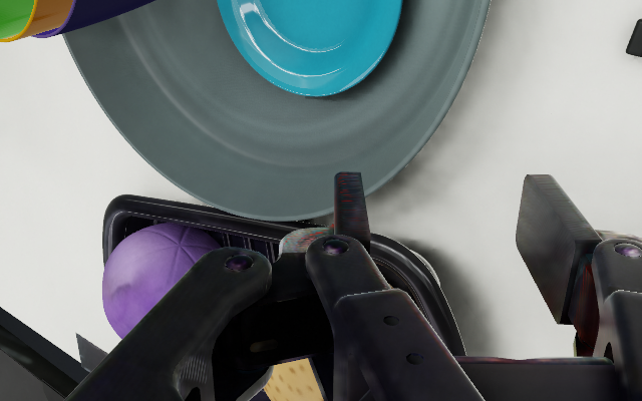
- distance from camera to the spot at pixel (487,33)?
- ~24.6 cm
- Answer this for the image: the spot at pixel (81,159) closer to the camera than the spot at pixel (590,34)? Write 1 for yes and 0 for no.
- 0
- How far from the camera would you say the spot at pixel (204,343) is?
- ~10.0 cm
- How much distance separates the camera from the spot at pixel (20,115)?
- ~47.7 cm
